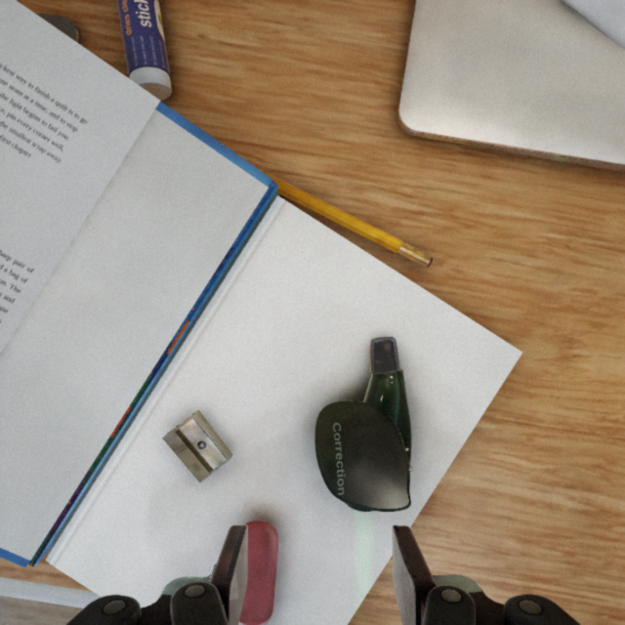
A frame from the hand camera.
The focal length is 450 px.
farther from camera: the dark green correction tape seen at (363,437) than the yellow pencil seen at (361,228)? no
Please verify whether the lens is less than 12 cm from pixel (52,403). no
How far does the pencil sharpener seen at (196,457) lie from the point of view of this shot? Answer in centimeters. Answer in a sentence. Seen from the camera, the pencil sharpener seen at (196,457) lies at a depth of 22.7 cm.
